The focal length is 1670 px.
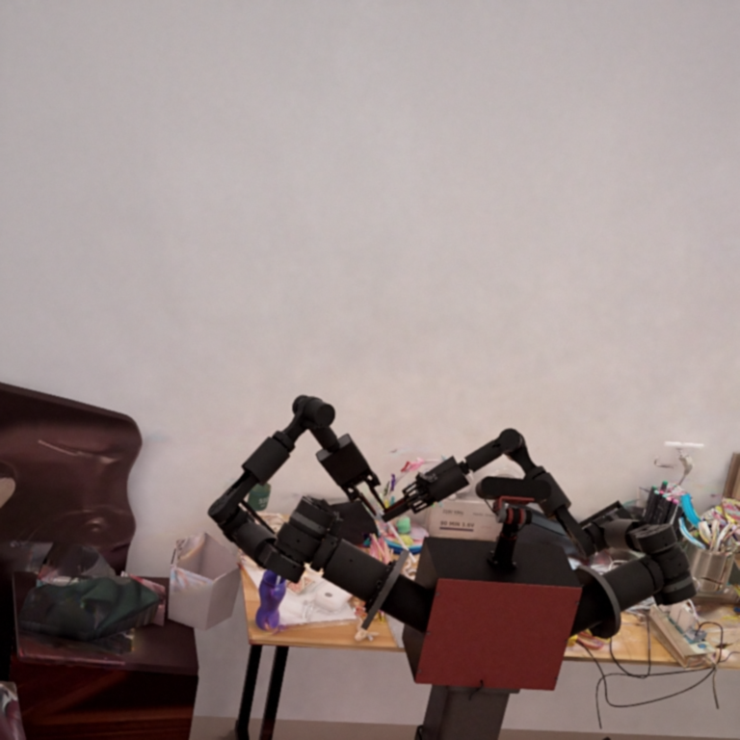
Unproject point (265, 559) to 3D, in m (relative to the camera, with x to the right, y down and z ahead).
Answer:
(-0.224, 0.406, 3.572)

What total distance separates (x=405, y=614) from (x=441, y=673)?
158mm

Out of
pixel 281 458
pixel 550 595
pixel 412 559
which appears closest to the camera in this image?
pixel 550 595

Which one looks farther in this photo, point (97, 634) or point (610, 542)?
point (97, 634)

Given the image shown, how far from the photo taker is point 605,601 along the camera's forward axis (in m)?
3.58

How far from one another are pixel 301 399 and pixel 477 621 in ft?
2.43

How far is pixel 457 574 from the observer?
11.333 ft

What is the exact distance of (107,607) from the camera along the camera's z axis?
4.33 m

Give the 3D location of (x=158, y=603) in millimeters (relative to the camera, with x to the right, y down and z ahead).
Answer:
(-560, 619, 4411)

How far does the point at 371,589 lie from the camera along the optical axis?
349.2 centimetres

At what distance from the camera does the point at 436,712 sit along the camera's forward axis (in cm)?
366.9

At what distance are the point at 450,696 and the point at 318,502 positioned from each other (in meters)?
1.08

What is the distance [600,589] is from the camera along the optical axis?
3.58 metres

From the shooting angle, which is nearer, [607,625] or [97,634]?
[607,625]

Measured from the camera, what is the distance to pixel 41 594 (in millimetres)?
4297

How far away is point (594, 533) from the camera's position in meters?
4.01

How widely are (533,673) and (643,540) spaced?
39.4 cm

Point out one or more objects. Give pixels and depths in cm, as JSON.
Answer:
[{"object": "cylindrical container", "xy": [703, 558], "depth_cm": 455.9}, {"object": "dark green bag", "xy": [88, 595], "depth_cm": 431.6}, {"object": "open tub", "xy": [202, 574], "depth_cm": 459.6}, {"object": "purple container", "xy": [275, 592], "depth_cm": 407.2}]
